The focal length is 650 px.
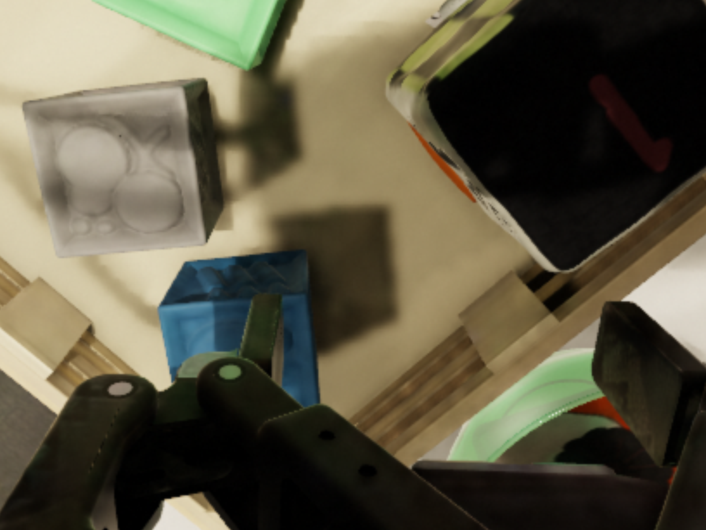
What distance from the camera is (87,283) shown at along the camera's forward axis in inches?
11.01

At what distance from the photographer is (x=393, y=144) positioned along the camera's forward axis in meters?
0.271

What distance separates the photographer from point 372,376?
304mm

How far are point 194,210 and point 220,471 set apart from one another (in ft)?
0.400

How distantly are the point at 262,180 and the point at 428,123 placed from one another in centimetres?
9.6

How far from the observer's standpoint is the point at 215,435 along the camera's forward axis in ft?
0.366

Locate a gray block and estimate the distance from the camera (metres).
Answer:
(147,148), 0.213 metres

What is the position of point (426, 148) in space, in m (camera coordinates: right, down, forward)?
(0.029, -0.048, 0.271)

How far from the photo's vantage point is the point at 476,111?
0.191 meters

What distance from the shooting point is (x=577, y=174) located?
0.657 ft

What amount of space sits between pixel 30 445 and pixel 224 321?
3.613 feet

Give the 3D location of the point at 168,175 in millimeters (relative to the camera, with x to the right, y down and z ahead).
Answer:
(-63, -30, 217)

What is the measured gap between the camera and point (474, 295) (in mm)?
294

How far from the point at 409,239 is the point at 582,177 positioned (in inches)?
3.76

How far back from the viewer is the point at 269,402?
0.350 feet
